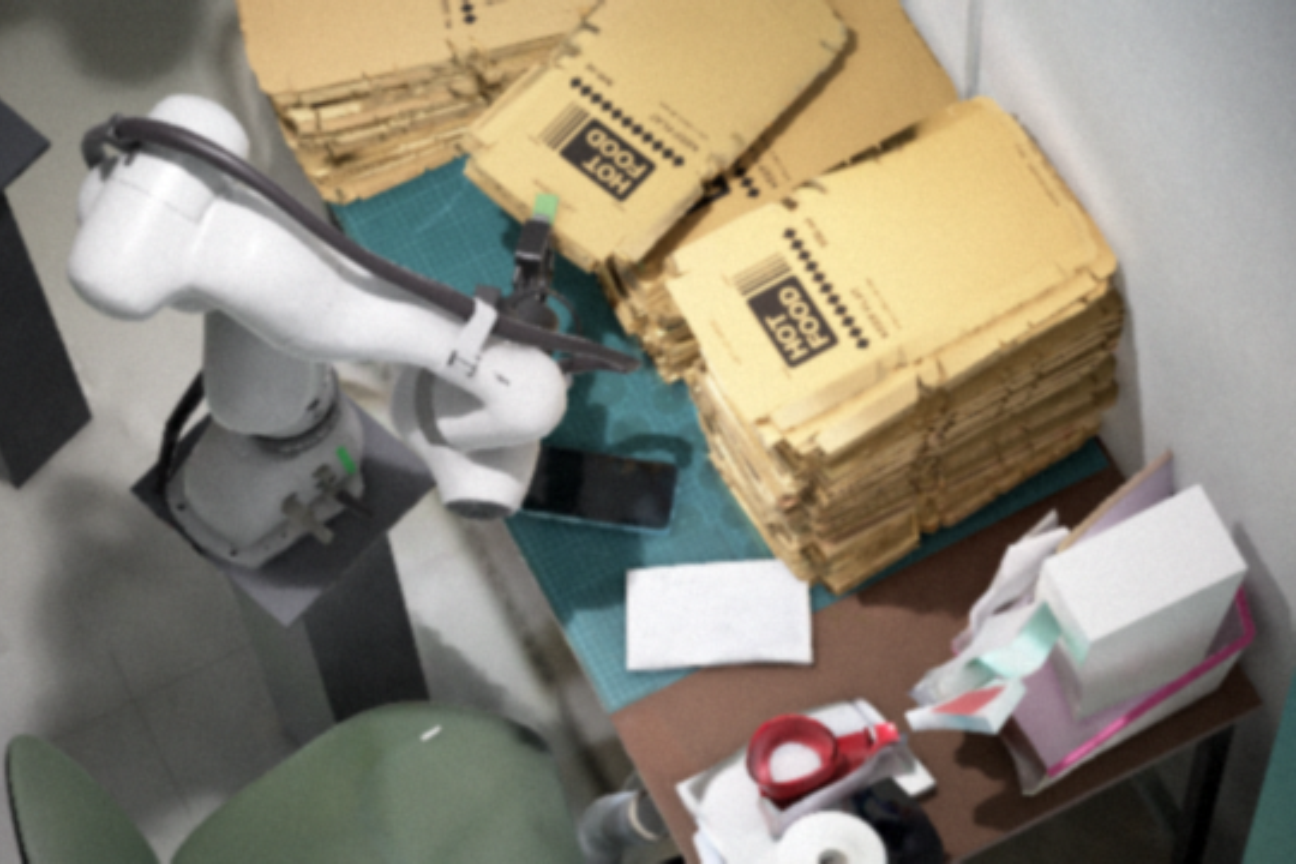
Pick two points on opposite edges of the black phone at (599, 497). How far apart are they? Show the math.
True span ≈ 8.2 cm
Edge pixels: (595, 525), (606, 453)
Apparent span = √((606 - 595)² + (525 - 453)²) = 73 px
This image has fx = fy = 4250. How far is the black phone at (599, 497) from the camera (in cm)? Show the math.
Distance = focal length · true span / apparent span = 4250 · 8.2 / 73 = 477.4 cm
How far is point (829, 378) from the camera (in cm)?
414.3
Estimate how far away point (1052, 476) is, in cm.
451.5
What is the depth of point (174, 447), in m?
4.538
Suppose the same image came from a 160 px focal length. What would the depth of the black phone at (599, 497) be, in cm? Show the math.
Distance = focal length · true span / apparent span = 160 · 8.2 / 73 = 18.0 cm
